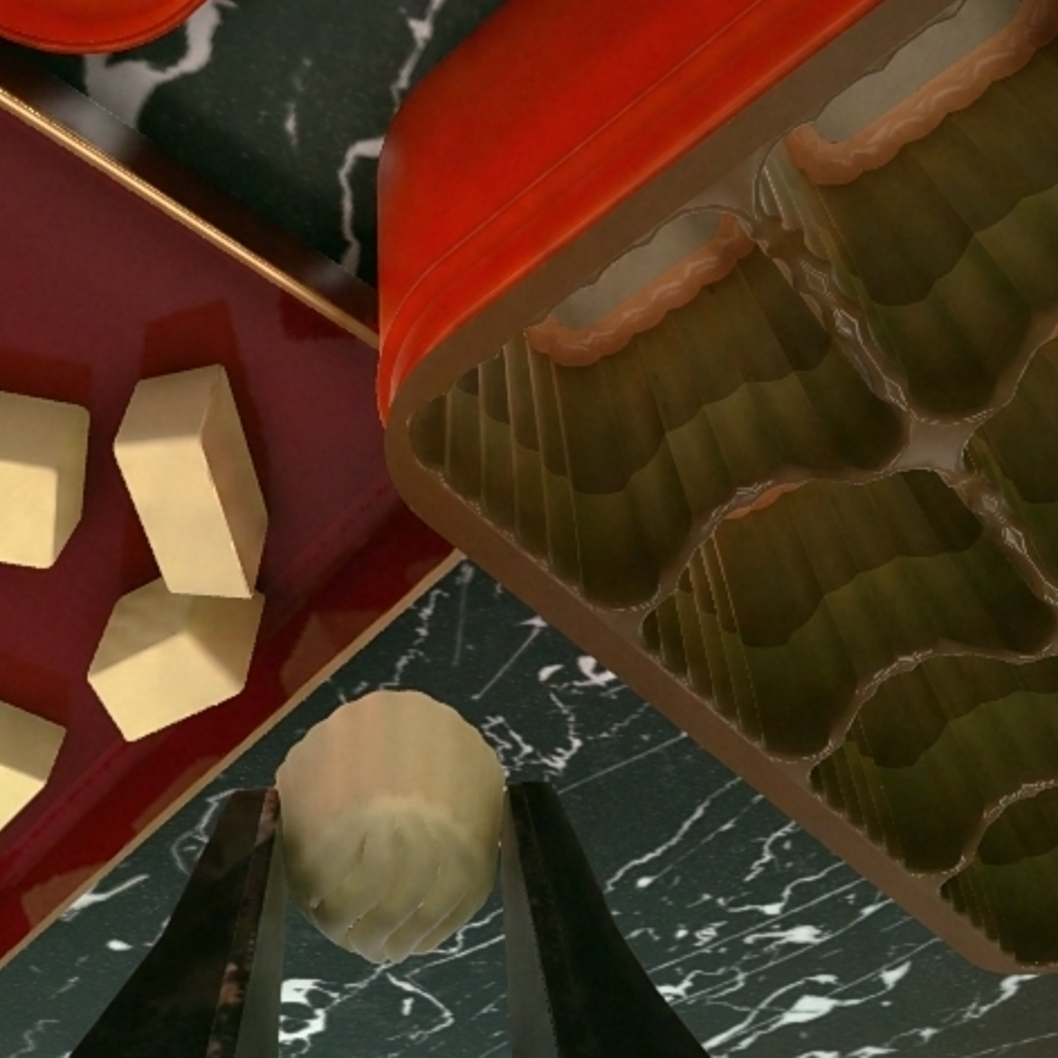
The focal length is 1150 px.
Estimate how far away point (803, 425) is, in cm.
13.9
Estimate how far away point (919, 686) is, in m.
0.205
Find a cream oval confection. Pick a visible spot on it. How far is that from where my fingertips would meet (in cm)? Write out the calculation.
Where the fingertips would meet: pixel (388, 881), depth: about 13.9 cm
Cream oval confection: pixel (425, 845), depth: about 11.7 cm
Forward = object depth - fingertip depth = 11.7 - 13.9 = -2.2 cm
Right of the fingertips: about 0.4 cm
Down from the fingertips: about -1.1 cm
Total distance = sqrt(forward^2 + right^2 + down^2) = sqrt((-2.2)^2 + 0.4^2 + (-1.1)^2) = 2.5 cm
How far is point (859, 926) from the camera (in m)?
0.321
